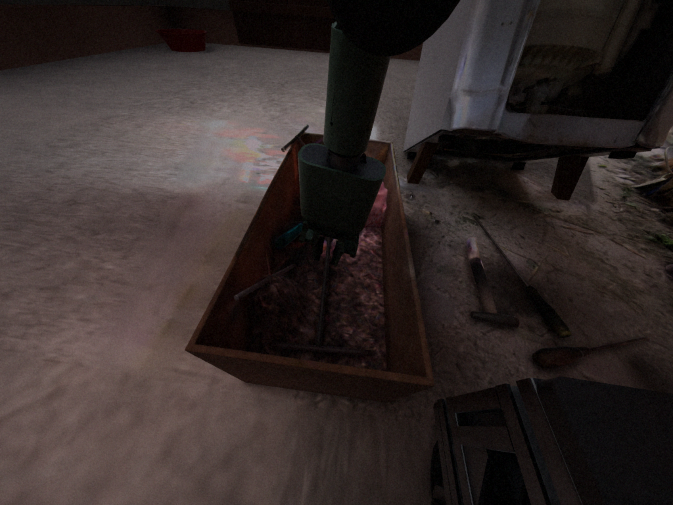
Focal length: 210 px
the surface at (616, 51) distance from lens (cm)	54.9
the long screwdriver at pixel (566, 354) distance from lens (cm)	42.2
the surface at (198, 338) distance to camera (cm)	23.5
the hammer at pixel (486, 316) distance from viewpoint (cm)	48.2
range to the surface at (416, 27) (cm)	8.3
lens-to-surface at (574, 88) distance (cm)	73.0
